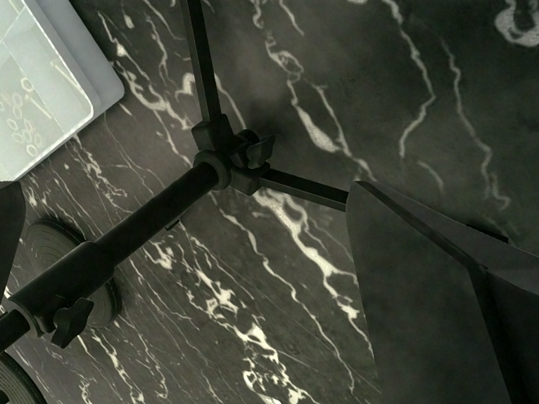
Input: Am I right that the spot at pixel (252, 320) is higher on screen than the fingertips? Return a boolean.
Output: False
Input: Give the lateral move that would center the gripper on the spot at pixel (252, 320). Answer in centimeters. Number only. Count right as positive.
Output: +4.6
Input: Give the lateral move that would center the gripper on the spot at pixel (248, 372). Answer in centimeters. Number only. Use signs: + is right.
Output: +4.7
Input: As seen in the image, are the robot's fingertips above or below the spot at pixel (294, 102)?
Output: Below
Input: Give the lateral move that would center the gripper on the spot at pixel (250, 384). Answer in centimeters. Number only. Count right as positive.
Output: +5.0
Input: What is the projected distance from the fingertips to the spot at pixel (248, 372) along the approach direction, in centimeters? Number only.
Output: 5.4
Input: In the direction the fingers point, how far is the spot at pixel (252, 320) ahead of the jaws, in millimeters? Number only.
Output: 72
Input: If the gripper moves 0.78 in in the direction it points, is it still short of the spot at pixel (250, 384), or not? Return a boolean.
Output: True
